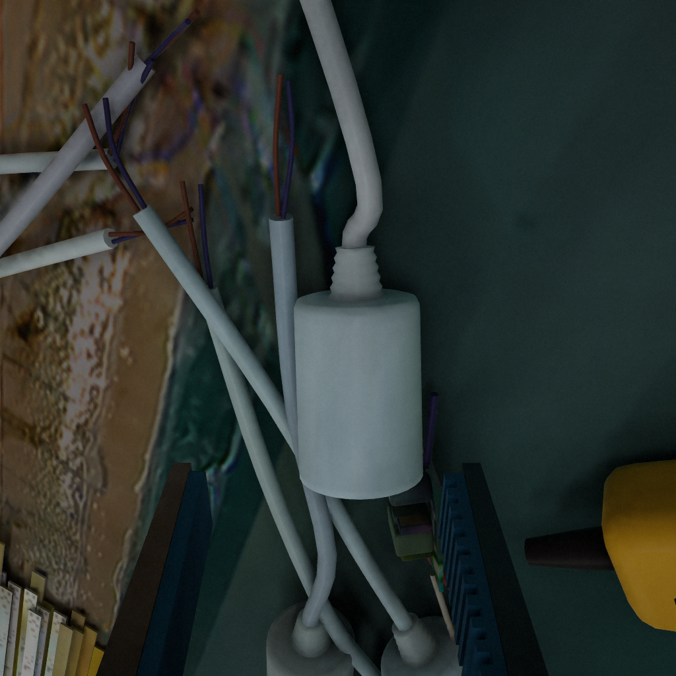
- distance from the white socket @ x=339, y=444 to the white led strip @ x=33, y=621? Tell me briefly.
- About 22.6 centimeters, straight-line.
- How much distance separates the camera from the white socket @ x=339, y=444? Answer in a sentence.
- I'd estimate 14.3 centimeters.
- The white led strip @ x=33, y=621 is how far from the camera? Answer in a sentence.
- The white led strip @ x=33, y=621 sits about 29.9 centimeters away.
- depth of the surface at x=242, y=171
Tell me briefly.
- Roughly 16.0 centimeters.
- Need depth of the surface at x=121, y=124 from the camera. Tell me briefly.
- Approximately 15.9 centimeters.
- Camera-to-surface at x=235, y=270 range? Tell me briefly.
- 17.5 centimeters, roughly.
